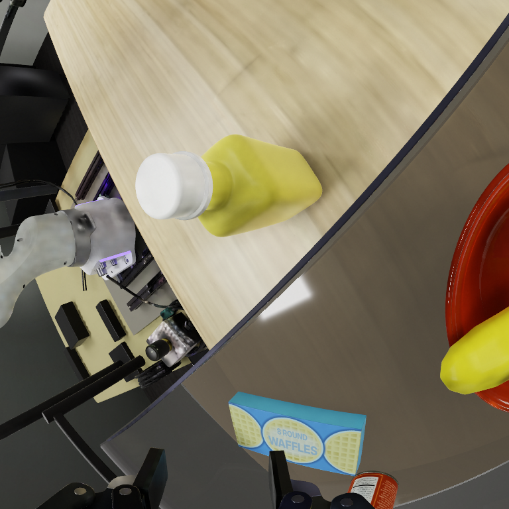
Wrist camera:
Please report the distance between the fingertips and pixel [322, 423]. (Unit: millimetres)

About 126 millimeters

lateral offset of pixel [345, 77] from the gripper fingers? (Unit: millimetres)

Right: 86 millimeters

To aim the TCP right at pixel [345, 77], is that up or down in the image?

Up

Tool tip moves 59 millimeters along its heading. Still short of pixel [345, 77] afterwards? Yes or no?

No

